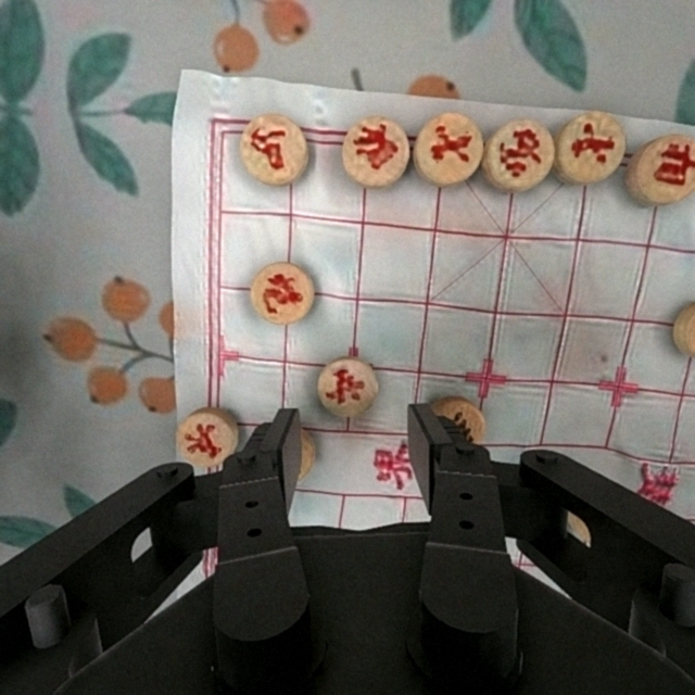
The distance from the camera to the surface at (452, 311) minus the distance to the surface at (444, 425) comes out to 37 millimetres.
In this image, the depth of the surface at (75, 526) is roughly 85 millimetres.
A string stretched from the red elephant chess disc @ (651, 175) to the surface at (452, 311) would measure 86 millimetres.
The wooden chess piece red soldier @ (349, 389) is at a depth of 175 millimetres.
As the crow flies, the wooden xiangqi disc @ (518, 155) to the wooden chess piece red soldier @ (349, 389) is 109 millimetres.
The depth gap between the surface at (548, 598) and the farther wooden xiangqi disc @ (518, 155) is 93 millimetres.
